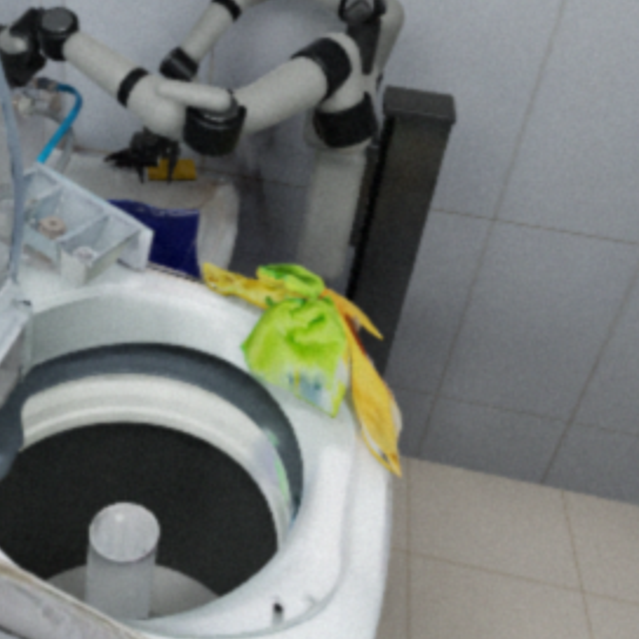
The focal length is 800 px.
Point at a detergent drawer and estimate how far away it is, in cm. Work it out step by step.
Position in the image: (92, 224)
Opposite edges: (57, 267), (98, 197)
Size in the image = sqrt((98 - 57)^2 + (267 - 197)^2) = 81 px
Physical size: about 13.1 cm
Depth = focal length * physical size / size in the image = 800 * 13.1 / 81 = 129.4 cm
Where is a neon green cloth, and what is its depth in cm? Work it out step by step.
Position in the image: (299, 330)
Opposite edges: (253, 328), (347, 348)
Size in the image = sqrt((347 - 253)^2 + (348 - 328)^2) = 96 px
Physical size: about 15.0 cm
Depth = focal length * physical size / size in the image = 800 * 15.0 / 96 = 125.0 cm
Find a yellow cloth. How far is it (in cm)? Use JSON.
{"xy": [217, 283], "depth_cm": 129.2}
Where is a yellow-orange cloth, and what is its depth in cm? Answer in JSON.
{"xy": [374, 391], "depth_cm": 117.6}
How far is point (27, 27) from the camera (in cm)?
124.3
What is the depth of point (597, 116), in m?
1.746
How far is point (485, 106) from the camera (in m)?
1.787
